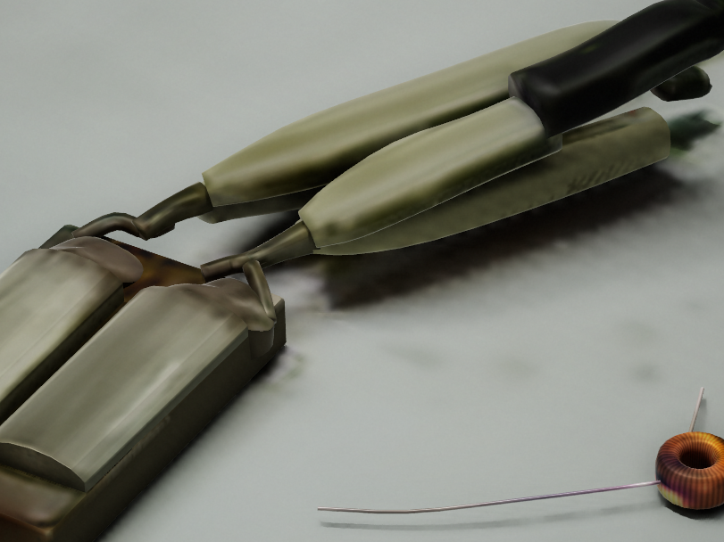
<question>camera to the beige test clip at pixel (x=528, y=151) distance pls</question>
<answer>about 491 millimeters</answer>
<question>Could you check which is nearer to the camera, the spot at pixel (x=285, y=12) or the coil at pixel (x=709, y=473)?</question>
<answer>the coil at pixel (x=709, y=473)</answer>
<question>Measured from the camera, is the spot at pixel (x=36, y=141) farther than the rectangular block at pixel (x=140, y=365)? True or false?</question>
<answer>true</answer>
<question>More than 200 millimeters between the camera and the spot at pixel (x=668, y=537)? True or false?</question>
<answer>true</answer>
<question>Estimate depth: the spot at pixel (x=5, y=398).</question>
<answer>about 454 millimeters</answer>
<question>The spot at pixel (x=536, y=306) — depth?</question>
<answer>about 492 millimeters</answer>
